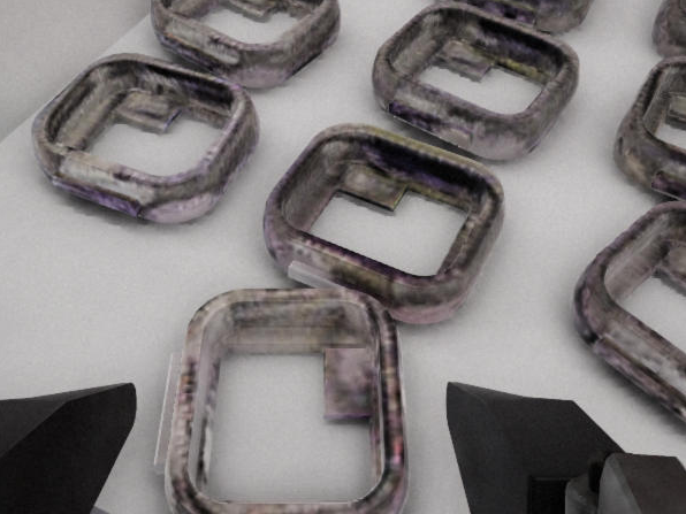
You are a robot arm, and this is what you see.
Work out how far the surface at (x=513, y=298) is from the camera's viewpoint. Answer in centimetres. Looks like 17 cm.
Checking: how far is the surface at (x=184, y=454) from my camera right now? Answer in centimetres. Depth: 13 cm.
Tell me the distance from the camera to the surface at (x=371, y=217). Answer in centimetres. Roughly 18 cm.
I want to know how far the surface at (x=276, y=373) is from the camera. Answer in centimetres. Roughly 15 cm.
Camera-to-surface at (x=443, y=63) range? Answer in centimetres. I'd estimate 22 cm.
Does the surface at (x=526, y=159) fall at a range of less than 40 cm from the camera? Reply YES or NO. YES
